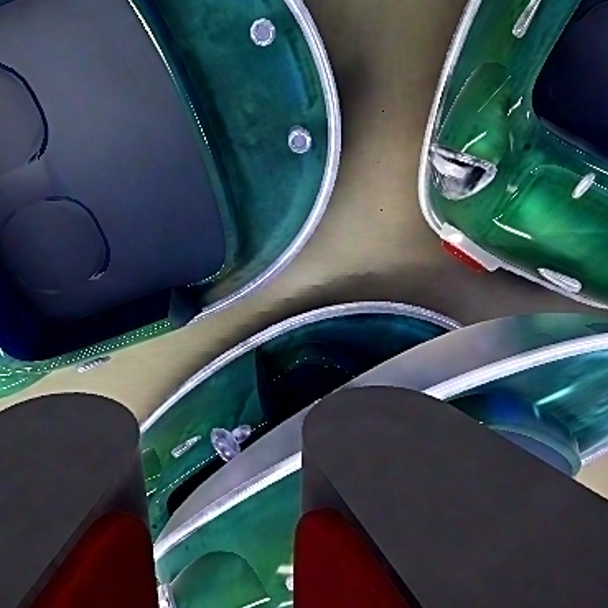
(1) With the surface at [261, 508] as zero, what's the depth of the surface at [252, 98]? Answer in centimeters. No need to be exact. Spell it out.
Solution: Four centimetres.
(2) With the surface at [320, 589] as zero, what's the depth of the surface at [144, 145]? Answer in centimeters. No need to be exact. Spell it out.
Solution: Fifteen centimetres.
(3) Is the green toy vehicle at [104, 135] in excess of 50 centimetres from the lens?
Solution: No.
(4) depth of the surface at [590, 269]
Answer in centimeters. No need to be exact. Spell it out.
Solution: Twenty-three centimetres.
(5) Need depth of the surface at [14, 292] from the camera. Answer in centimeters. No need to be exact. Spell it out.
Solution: Twenty-four centimetres.
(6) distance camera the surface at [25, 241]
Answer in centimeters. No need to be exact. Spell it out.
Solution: Twenty-three centimetres.
